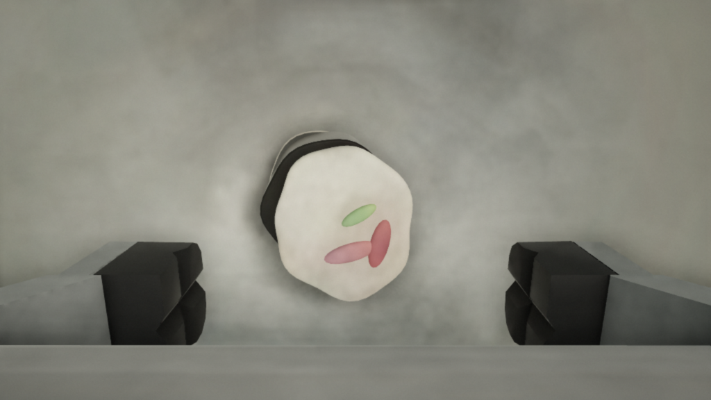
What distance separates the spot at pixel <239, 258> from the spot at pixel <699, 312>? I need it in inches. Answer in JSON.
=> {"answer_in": 4.0}
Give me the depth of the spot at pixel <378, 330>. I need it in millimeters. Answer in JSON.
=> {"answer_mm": 130}
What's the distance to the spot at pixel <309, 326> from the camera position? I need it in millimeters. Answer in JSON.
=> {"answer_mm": 130}
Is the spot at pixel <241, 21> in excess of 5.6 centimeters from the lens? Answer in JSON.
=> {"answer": true}
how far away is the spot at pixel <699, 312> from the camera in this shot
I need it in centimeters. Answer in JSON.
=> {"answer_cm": 5.5}
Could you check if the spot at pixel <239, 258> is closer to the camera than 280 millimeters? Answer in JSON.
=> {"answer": true}
